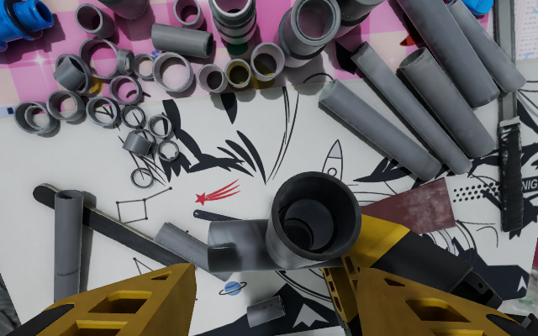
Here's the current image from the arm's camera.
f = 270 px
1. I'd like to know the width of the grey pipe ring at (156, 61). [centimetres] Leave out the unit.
3.5
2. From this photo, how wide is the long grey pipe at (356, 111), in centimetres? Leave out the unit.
2.4
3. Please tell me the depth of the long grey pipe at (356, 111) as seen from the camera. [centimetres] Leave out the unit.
24.8
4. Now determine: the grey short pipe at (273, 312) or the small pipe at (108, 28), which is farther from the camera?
grey short pipe
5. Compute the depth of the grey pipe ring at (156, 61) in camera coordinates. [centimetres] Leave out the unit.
23.5
